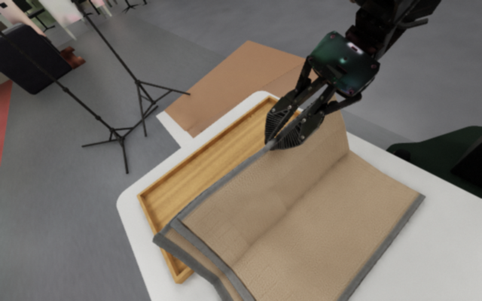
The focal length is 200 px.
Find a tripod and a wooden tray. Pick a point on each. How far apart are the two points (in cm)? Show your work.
Tripod: at (138, 84), depth ≈ 190.5 cm
Wooden tray: at (160, 180), depth ≈ 56.2 cm
Offset in the image plane ≈ 103.3 cm
Depth offset = 190.5 − 56.2 = 134.3 cm
Distance = √(offset in the image plane² + depth offset²) = √(103.3² + 134.3²) = 169.4 cm
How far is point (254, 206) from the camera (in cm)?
37.9
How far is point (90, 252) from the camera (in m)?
1.401
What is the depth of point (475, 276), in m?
0.316
